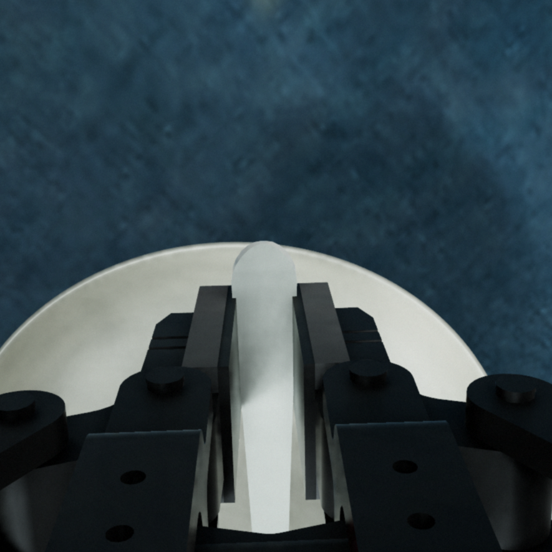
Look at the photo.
(1) If I'm looking through this camera, how far away is the spot at (279, 434) in centimeters?
Solution: approx. 16 centimetres
(2) If I'm looking through this camera, how far away is the spot at (96, 528) in centimeters?
Solution: approx. 8 centimetres
(3) If I'm looking through this camera, how far away is the spot at (242, 481) in centimeters?
Solution: approx. 23 centimetres
(4) If I'm looking through this camera, how far away is the spot at (466, 487) in centimeters?
Solution: approx. 8 centimetres
(5) If I'm looking through this camera, how far away is the spot at (58, 359) in centimeters?
Solution: approx. 22 centimetres
(6) If I'm looking through this camera, how far away is the spot at (80, 371) in centimeters?
Solution: approx. 22 centimetres
(7) Work out how far the spot at (73, 445) is from the camera's viewpoint. (in centimeters)
Solution: approx. 11 centimetres
